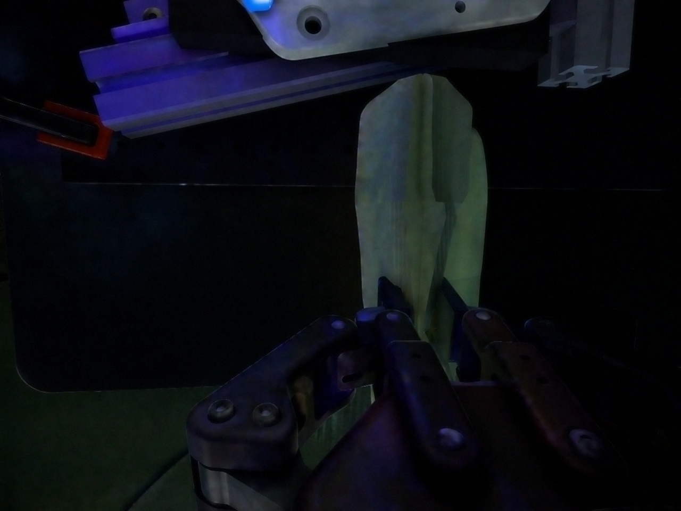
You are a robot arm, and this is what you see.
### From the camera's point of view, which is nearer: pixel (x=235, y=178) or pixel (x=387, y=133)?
Pixel (x=387, y=133).

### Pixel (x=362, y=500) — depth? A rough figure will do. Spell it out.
Seven centimetres.

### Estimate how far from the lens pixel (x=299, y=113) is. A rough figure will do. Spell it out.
Twenty-six centimetres.

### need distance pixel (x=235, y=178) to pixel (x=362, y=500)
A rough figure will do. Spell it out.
Twenty-three centimetres.

